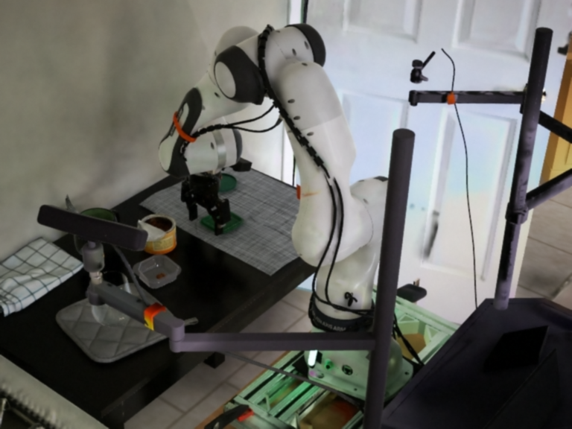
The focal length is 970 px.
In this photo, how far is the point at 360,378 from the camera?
1887 millimetres

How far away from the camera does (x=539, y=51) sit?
5.404 feet

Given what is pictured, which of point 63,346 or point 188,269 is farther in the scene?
point 188,269

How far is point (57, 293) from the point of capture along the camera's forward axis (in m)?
2.168

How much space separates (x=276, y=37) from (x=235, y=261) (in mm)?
684

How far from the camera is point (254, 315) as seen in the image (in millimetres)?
2250

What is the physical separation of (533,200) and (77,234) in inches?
35.50

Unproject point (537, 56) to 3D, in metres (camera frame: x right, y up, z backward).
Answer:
(0.427, 0.268, -1.654)

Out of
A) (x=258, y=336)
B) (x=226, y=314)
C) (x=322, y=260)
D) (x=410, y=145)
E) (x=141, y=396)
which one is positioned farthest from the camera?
(x=226, y=314)

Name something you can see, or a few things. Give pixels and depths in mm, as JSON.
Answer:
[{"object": "opened food can", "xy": [155, 243], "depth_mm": 2282}, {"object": "checked white towel", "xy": [19, 288], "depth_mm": 2134}, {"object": "clear plastic container", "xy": [147, 269], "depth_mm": 2243}]

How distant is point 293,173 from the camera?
123.06 inches

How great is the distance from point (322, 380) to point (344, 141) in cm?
49.1

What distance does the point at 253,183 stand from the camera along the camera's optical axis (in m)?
2.583

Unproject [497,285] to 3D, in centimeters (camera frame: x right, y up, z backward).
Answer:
(42.1, -14.1, -193.2)

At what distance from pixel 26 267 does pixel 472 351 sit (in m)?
1.028

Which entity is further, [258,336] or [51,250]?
[51,250]

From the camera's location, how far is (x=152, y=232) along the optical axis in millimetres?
2263

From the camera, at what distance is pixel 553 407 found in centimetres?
172.1
